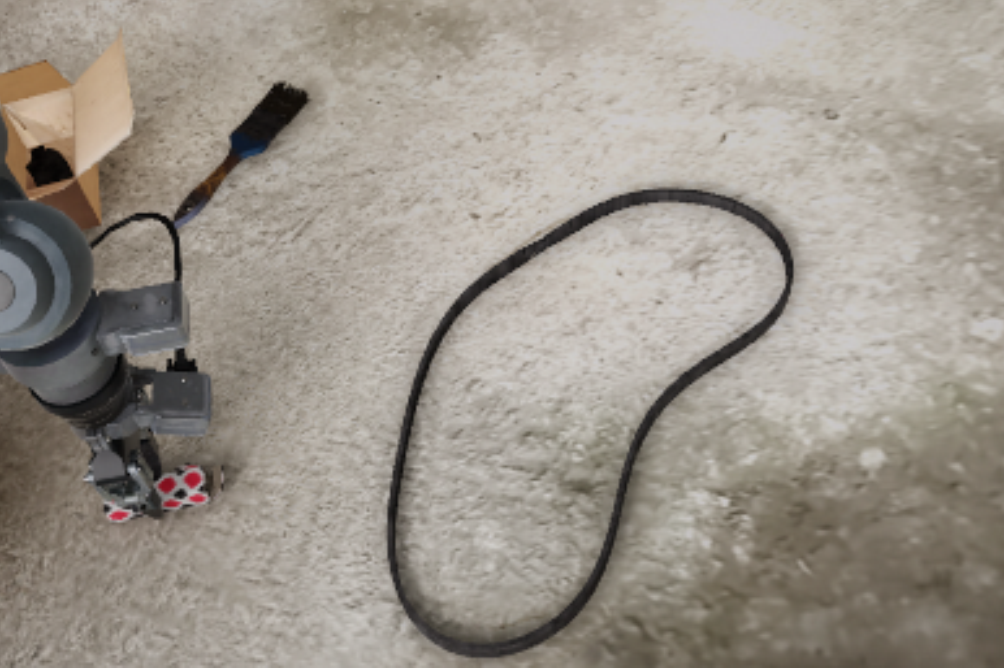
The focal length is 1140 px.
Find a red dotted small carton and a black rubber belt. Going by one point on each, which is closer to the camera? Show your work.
Red dotted small carton: at (201, 489), depth ≈ 92.4 cm
Black rubber belt: at (474, 651), depth ≈ 81.2 cm
Depths: 81.2 < 92.4
Closer: black rubber belt
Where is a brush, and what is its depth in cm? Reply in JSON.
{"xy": [279, 110], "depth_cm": 122.9}
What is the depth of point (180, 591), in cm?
89.3
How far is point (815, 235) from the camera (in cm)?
102.3
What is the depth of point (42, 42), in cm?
140.2
